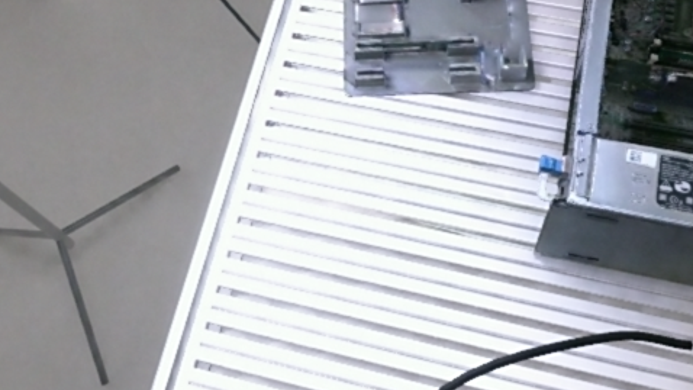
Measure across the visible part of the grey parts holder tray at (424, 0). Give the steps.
Physical size ≈ 22.2 cm
Edges: (343, 10), (526, 4)
Apparent size = √((526 − 343)² + (10 − 4)²) = 183 px
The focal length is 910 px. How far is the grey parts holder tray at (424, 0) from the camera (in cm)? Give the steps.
Distance = focal length × physical size ÷ apparent size = 910 × 22.2 ÷ 183 = 110.4 cm
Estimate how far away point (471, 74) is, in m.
1.041
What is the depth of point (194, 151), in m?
1.961
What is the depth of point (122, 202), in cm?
183.2
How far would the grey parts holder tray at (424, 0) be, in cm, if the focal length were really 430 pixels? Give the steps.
Distance = focal length × physical size ÷ apparent size = 430 × 22.2 ÷ 183 = 52.2 cm
